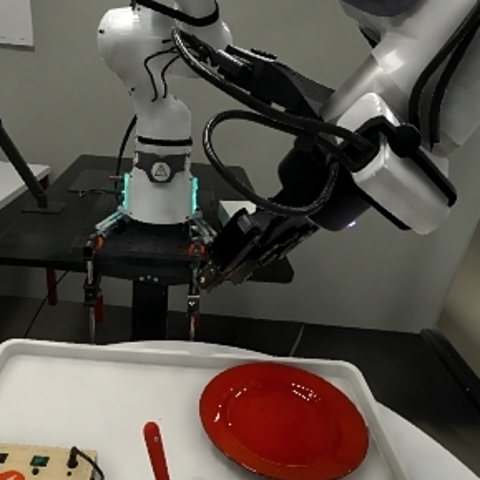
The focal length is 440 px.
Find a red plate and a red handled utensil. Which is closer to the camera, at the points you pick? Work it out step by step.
Red plate: at (271, 399), depth ≈ 73.9 cm
Red handled utensil: at (155, 445), depth ≈ 44.2 cm
Depths: 44.2 < 73.9
Closer: red handled utensil
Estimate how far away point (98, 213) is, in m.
1.031
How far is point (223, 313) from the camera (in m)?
2.362
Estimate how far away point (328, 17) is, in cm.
170.9
